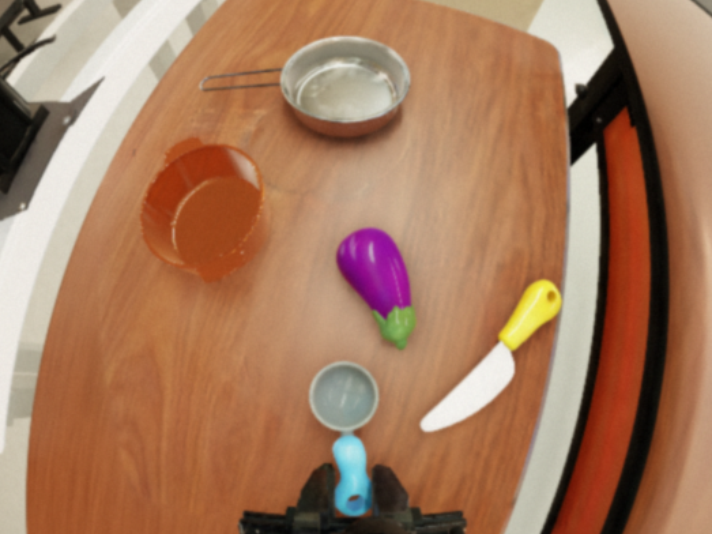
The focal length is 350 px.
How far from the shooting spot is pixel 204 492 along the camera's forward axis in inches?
7.40

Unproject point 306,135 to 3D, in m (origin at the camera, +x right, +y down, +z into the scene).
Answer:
(-0.038, -0.102, 0.258)

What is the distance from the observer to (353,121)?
228mm

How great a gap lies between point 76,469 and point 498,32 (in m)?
0.574

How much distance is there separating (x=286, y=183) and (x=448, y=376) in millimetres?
174

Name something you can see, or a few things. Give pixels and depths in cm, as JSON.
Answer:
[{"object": "orange pot", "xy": [226, 195], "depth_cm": 24.1}, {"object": "purple eggplant", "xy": [369, 248], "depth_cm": 21.0}, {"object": "yellow-handled knife", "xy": [549, 301], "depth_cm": 21.6}, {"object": "silver pan", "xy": [345, 97], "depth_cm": 26.7}, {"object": "blue-handled ladle", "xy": [343, 397], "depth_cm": 18.9}]

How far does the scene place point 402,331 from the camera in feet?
0.680

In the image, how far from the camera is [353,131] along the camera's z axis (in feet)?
0.810

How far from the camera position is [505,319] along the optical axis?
0.734 feet

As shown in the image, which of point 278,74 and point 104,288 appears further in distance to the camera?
point 278,74

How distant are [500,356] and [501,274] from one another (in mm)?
57

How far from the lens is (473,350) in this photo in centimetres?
21.8

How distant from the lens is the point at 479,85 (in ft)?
0.913

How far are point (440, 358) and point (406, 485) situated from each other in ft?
0.284

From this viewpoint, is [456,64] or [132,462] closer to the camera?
[132,462]

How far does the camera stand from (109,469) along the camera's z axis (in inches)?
7.34

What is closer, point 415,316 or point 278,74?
point 415,316

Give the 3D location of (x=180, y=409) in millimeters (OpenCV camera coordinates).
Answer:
(-118, 95, 203)
